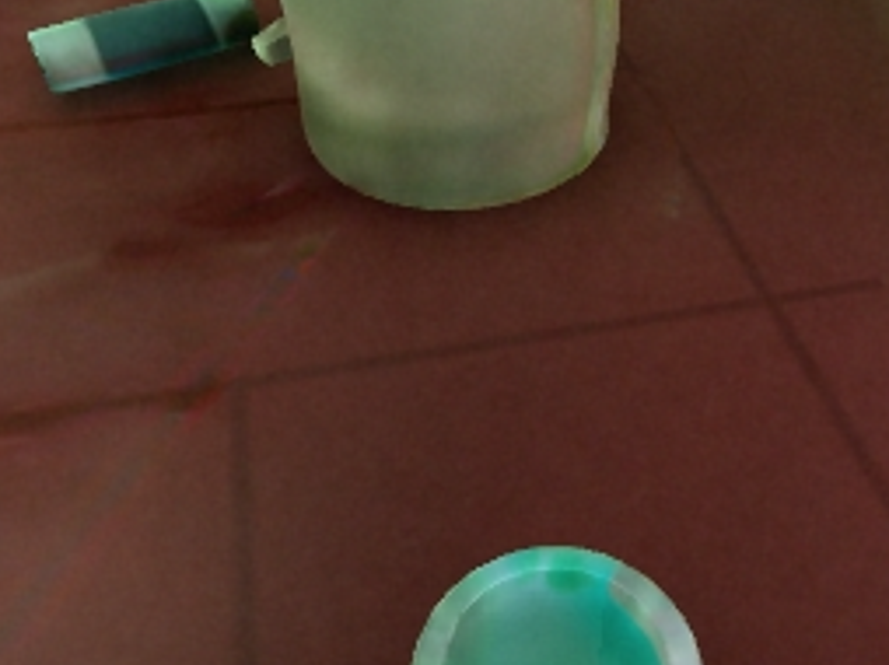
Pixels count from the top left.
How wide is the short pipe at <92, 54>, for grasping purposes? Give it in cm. About 2.1 centimeters.
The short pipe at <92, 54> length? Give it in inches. About 2.7 inches.
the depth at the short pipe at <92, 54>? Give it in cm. About 28.4 centimeters.
